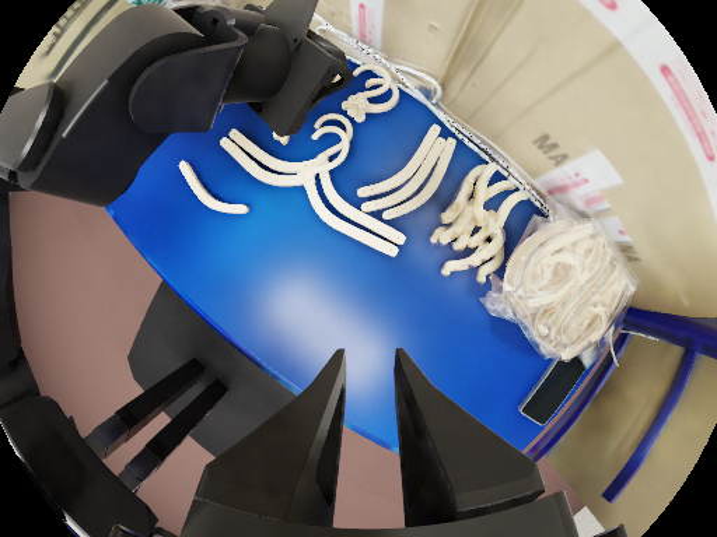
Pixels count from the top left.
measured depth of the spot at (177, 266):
301 millimeters
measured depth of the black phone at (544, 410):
298 millimeters
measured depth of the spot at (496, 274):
295 millimeters
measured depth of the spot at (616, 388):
300 millimeters
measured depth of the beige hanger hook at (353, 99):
259 millimeters
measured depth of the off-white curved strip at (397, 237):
283 millimeters
